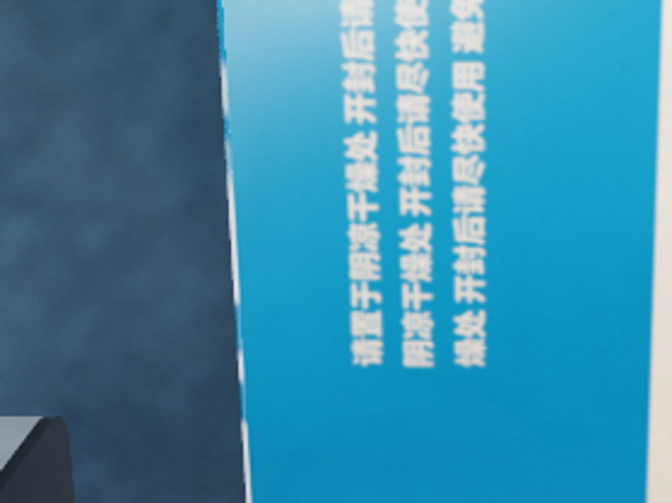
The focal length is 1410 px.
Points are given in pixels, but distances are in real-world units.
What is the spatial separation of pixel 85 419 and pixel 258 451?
0.364ft

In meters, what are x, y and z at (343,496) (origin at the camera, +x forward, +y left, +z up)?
(0.154, -0.001, -0.027)

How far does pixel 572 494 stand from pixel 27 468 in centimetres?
5.8

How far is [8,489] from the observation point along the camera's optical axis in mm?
148

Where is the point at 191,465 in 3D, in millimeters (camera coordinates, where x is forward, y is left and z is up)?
(259, 26, -39)

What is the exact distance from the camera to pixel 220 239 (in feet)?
0.80

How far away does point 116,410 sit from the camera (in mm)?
257

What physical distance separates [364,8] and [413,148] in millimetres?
15

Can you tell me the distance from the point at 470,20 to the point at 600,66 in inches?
0.53

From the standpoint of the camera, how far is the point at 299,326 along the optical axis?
149 millimetres

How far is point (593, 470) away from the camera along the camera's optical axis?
0.15 meters

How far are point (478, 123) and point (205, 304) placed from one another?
117mm

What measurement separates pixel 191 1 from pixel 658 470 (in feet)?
0.40

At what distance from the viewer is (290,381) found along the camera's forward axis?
151 mm

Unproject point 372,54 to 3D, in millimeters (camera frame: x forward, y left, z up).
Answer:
(140, -4, 20)

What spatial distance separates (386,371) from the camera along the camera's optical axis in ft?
0.49

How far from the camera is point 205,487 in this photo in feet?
0.85

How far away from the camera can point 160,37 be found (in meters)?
0.24
